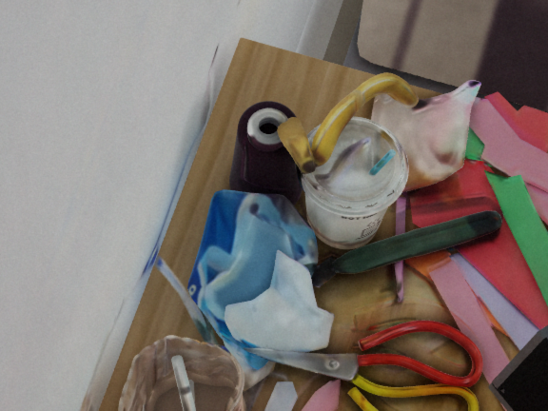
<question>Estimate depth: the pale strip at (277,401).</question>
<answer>Roughly 104.7 cm</answer>
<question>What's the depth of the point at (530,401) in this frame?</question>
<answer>Roughly 85.7 cm</answer>
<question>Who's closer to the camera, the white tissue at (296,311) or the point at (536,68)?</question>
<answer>The white tissue at (296,311)</answer>
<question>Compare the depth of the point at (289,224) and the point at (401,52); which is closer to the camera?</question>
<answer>The point at (289,224)</answer>
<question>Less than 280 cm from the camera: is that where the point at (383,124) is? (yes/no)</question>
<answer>Yes</answer>
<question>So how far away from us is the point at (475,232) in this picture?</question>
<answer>Roughly 109.9 cm</answer>
